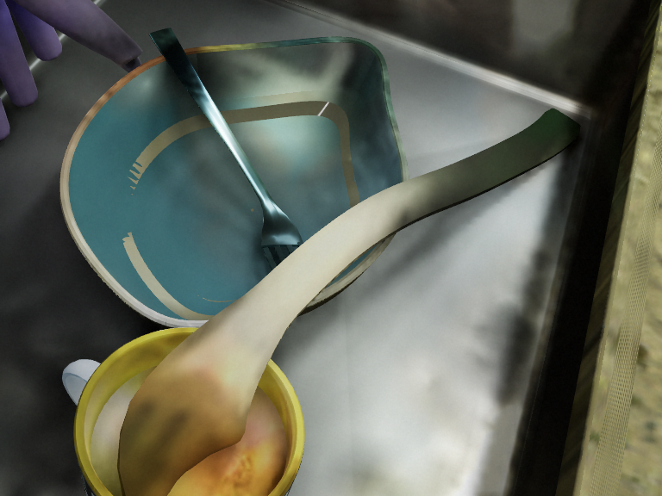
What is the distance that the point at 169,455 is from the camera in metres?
0.307

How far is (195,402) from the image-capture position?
308 millimetres

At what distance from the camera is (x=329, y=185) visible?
482 millimetres

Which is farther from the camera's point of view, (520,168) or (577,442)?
(520,168)

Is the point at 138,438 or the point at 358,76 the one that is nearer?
the point at 138,438

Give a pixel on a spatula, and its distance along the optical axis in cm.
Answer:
(223, 386), 31.0 cm

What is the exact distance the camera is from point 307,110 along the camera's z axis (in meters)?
0.504

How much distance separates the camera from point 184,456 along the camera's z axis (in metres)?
0.311

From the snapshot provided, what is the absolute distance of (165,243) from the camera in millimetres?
436

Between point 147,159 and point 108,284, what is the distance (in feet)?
0.409

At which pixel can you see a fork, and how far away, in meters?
[279,236], 0.439 meters

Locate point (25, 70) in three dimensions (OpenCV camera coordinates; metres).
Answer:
(-0.181, -0.106, 0.465)

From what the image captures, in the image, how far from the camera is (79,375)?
338 mm

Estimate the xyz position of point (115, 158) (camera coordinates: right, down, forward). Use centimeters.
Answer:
(-12.0, -5.0, 43.6)

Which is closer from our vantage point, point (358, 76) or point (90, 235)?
point (90, 235)

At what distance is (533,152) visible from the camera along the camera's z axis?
52.0 cm

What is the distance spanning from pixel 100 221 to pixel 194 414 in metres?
0.143

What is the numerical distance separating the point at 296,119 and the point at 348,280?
0.161m

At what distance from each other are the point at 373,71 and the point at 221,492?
11.13 inches
